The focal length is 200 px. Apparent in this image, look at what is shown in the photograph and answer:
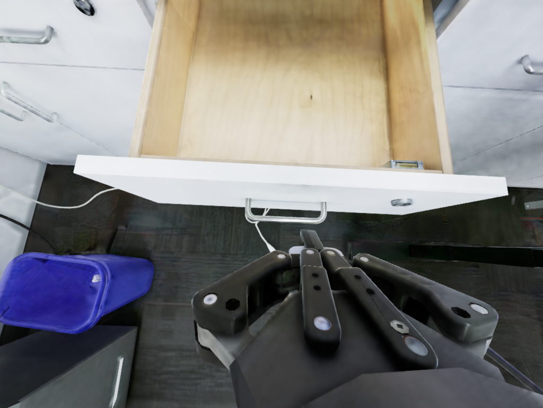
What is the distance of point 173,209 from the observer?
3.231ft

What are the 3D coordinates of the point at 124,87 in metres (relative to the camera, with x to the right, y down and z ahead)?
(-0.312, -0.246, 0.423)

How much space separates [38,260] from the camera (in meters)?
0.672

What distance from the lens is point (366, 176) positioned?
0.195m

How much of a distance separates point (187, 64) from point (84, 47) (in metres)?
0.183

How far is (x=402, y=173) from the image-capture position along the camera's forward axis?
7.74 inches

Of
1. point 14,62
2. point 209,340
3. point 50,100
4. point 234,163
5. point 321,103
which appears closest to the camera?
point 209,340

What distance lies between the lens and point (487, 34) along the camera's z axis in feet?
0.947

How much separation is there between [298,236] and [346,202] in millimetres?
728

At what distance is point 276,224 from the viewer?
0.980 meters

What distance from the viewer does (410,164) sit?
23.2 centimetres

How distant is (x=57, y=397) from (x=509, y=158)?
1496 mm

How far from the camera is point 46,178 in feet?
2.982

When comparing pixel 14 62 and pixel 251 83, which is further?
pixel 14 62

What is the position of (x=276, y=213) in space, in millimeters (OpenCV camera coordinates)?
(22, 49, 990)

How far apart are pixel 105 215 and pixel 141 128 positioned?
3.326ft

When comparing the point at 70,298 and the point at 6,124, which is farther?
the point at 70,298
